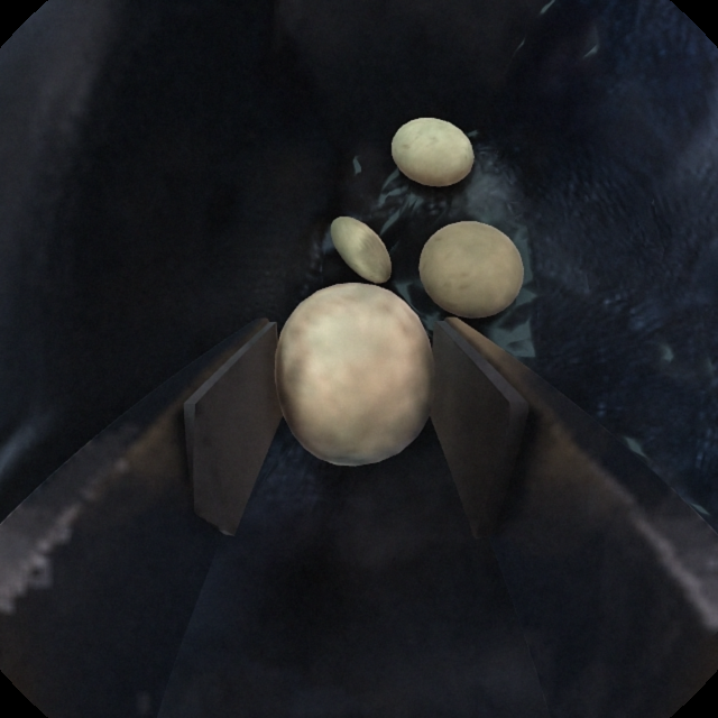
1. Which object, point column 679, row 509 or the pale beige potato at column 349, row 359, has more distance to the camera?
The pale beige potato at column 349, row 359.
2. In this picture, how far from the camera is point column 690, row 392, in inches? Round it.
3 in.
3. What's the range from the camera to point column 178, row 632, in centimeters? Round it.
3 cm.
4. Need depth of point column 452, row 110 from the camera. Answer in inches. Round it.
4 in.
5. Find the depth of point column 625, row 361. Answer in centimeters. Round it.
9 cm.
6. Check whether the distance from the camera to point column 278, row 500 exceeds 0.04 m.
Yep.
